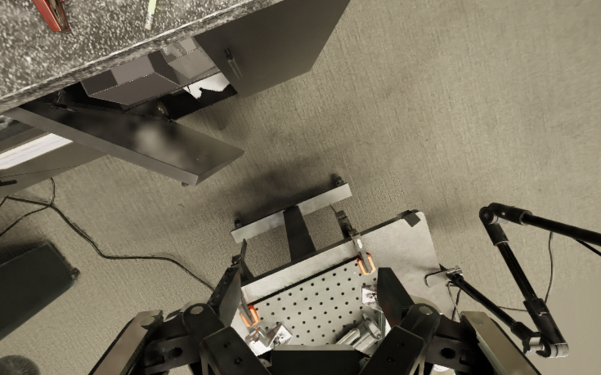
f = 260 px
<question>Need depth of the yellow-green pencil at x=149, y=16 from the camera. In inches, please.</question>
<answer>13.0</answer>
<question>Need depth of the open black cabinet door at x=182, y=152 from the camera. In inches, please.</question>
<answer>21.4</answer>
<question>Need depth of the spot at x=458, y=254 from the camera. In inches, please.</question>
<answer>57.8</answer>
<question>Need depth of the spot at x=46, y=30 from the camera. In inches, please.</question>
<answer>12.9</answer>
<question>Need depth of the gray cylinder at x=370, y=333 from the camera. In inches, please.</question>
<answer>20.9</answer>
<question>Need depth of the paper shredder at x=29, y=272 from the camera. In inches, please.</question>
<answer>41.7</answer>
